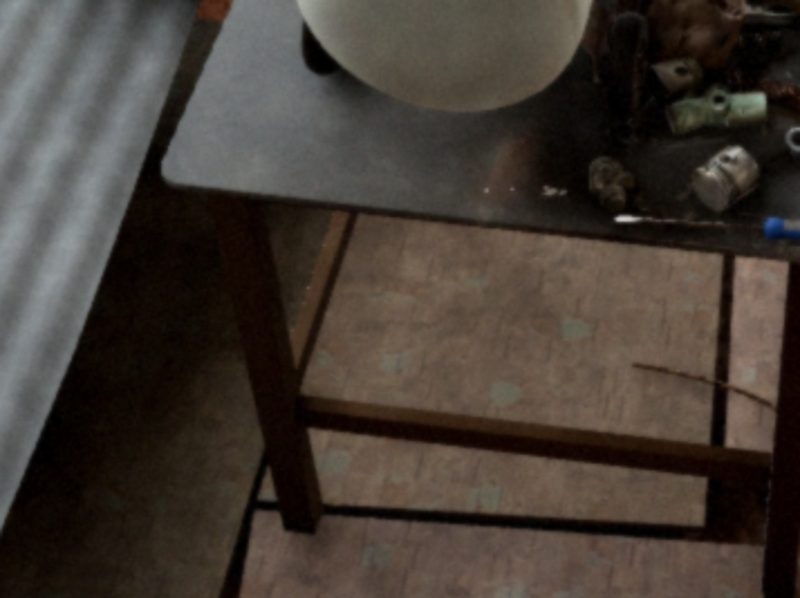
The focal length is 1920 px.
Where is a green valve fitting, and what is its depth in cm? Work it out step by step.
Location: (754, 108)
Endpoints: (665, 112), (765, 101)
Size in pixels = √((765 - 665)² + (112 - 101)²) = 101 px
True size ≈ 10.8 cm
Distance from the camera = focal length · true size / size in pixels = 1920 · 10.8 / 101 = 205.3 cm
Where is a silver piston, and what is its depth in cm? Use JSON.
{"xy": [722, 189], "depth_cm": 193.5}
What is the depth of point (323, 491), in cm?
256.0
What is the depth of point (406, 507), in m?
2.543
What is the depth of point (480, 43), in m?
1.835
